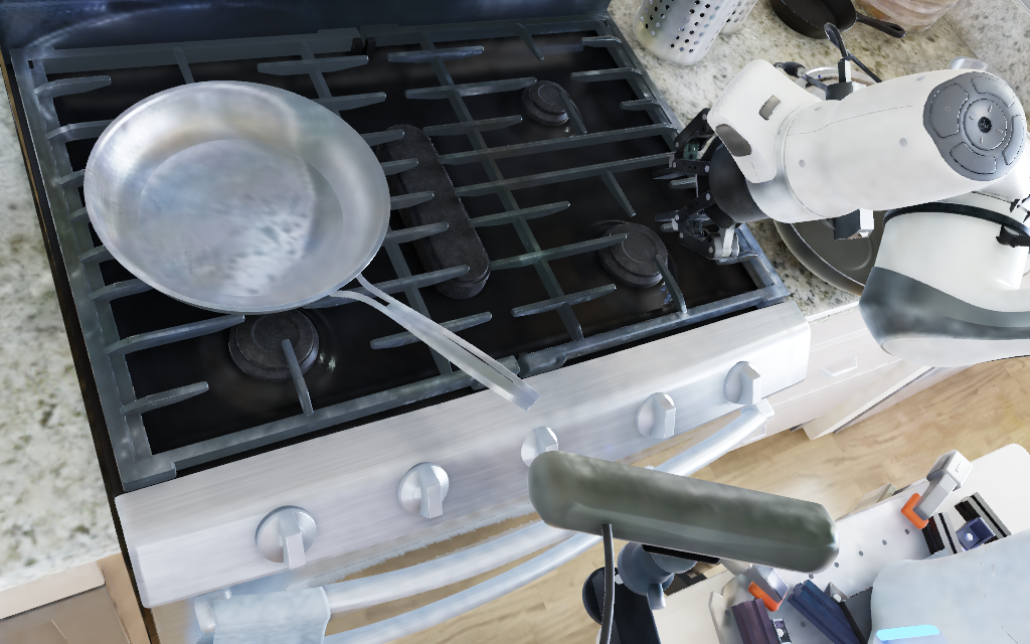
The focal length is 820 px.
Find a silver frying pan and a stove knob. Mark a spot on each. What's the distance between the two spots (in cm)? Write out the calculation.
Silver frying pan: pixel (278, 171), depth ≈ 83.9 cm
Stove knob: pixel (663, 410), depth ≈ 85.0 cm
Difference across the image ≈ 46.3 cm
Depth difference = 85.0 − 83.9 = 1.1 cm
Total distance = √(difference across the image² + depth difference²) = √(46.3² + 1.1²) = 46.3 cm
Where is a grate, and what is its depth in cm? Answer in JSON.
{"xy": [55, 181], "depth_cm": 77.5}
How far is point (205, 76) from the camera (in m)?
0.936
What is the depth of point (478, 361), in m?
0.699
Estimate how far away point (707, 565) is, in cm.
92.4
